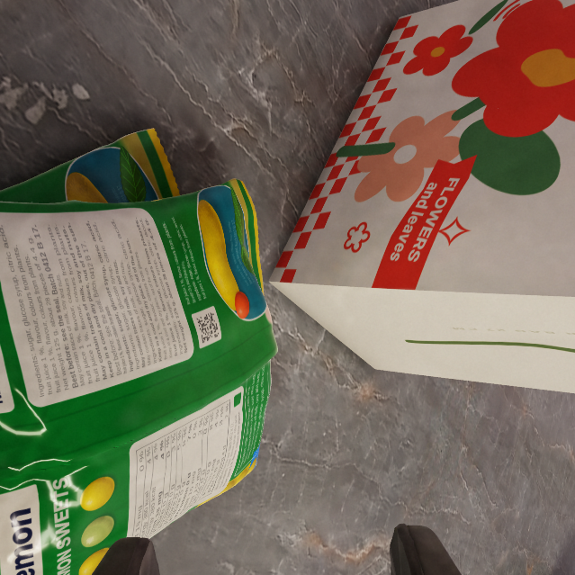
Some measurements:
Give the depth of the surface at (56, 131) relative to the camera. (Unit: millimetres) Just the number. 234
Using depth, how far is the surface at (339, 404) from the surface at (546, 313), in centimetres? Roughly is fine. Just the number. 17
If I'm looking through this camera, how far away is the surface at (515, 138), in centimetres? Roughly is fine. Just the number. 25
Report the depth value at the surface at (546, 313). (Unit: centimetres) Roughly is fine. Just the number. 23
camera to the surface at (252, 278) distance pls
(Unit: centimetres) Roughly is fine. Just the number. 24
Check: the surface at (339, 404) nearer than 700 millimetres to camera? Yes.
